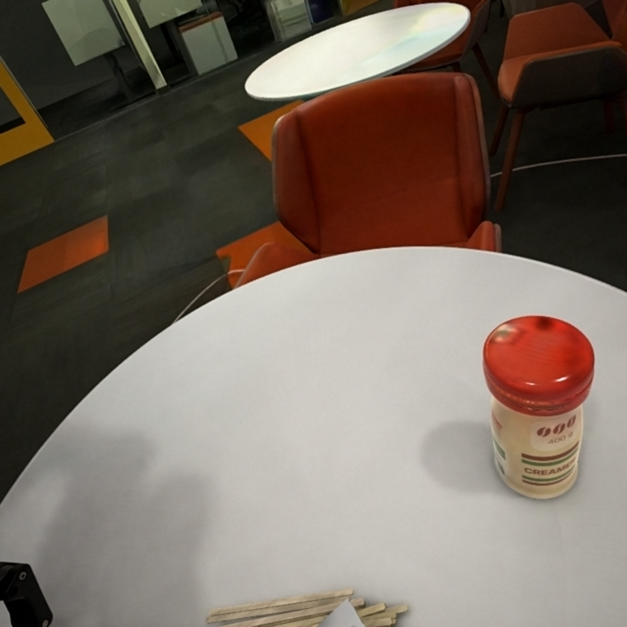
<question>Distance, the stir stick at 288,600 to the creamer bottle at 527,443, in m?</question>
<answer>Close to 0.258 m.</answer>
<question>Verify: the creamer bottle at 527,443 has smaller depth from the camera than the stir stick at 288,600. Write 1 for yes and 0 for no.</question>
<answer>1</answer>
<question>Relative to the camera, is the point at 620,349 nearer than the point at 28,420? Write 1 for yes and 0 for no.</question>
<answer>1</answer>
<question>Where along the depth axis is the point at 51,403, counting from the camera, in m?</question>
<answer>1.924 m or so.</answer>
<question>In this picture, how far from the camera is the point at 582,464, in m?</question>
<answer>Roughly 0.426 m from the viewpoint.</answer>
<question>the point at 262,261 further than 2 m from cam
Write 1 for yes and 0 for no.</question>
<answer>0</answer>
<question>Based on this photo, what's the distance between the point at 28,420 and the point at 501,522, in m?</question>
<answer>Looks like 2.027 m.</answer>
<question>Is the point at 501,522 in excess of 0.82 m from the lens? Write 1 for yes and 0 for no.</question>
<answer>0</answer>
